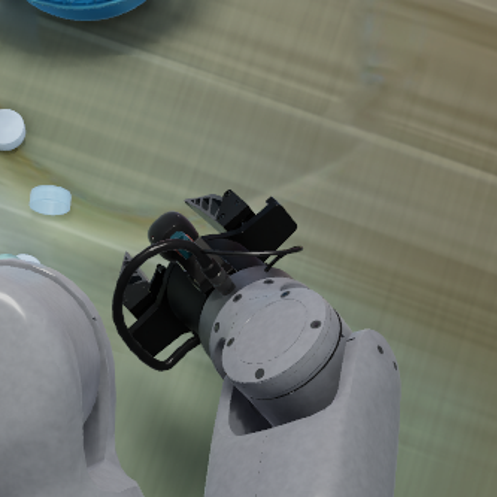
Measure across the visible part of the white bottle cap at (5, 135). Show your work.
Real size: about 3.4 cm
Edges: (5, 109), (5, 150)
Size in pixels = 150 - 109 = 41 px
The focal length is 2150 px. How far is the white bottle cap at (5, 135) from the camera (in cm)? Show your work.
Distance from the camera = focal length * real size / size in pixels = 2150 * 3.4 / 41 = 178.3 cm
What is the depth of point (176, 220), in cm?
141.8
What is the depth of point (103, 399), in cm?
116.8
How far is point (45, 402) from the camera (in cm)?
108.0
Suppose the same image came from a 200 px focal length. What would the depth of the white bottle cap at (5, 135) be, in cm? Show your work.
Distance from the camera = focal length * real size / size in pixels = 200 * 3.4 / 41 = 16.6 cm
